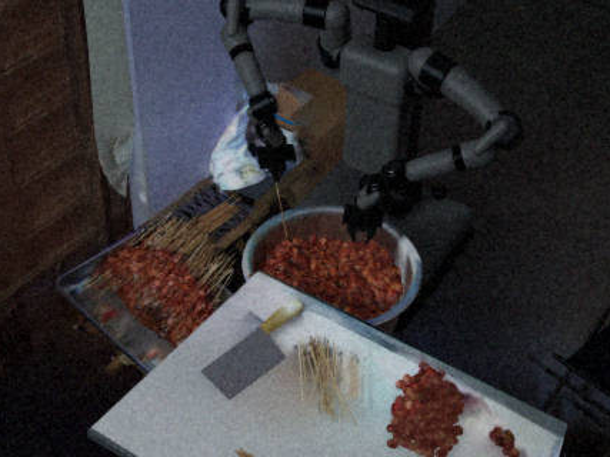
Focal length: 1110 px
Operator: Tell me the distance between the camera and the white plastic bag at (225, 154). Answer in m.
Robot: 3.31
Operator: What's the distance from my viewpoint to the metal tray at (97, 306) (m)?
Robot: 2.96
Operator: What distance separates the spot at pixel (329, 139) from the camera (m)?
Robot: 3.53
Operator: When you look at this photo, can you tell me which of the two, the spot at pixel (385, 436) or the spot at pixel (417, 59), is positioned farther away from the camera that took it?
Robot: spot at pixel (417, 59)
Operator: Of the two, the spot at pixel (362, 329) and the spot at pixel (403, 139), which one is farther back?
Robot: spot at pixel (403, 139)
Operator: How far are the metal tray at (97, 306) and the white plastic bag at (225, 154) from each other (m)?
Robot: 0.64
